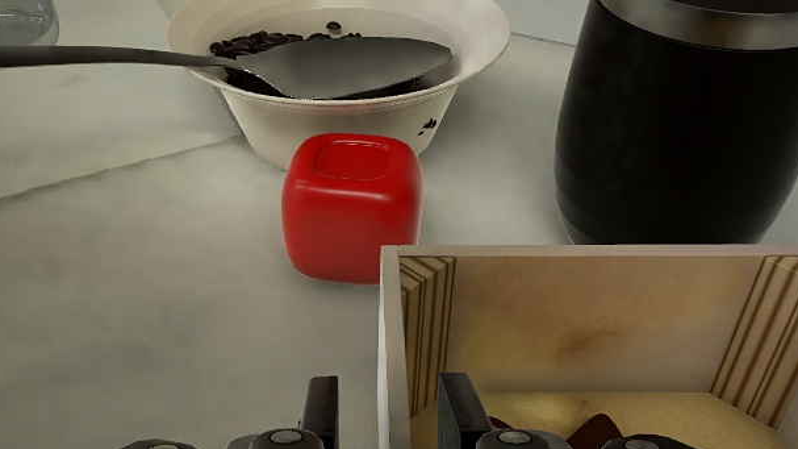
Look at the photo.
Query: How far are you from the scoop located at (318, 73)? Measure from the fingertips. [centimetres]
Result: 23.6
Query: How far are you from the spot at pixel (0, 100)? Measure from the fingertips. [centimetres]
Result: 33.7
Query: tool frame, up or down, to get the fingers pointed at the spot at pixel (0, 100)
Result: up
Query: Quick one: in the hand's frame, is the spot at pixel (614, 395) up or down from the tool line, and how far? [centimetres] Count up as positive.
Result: -2.4
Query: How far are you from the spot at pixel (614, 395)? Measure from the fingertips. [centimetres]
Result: 12.2
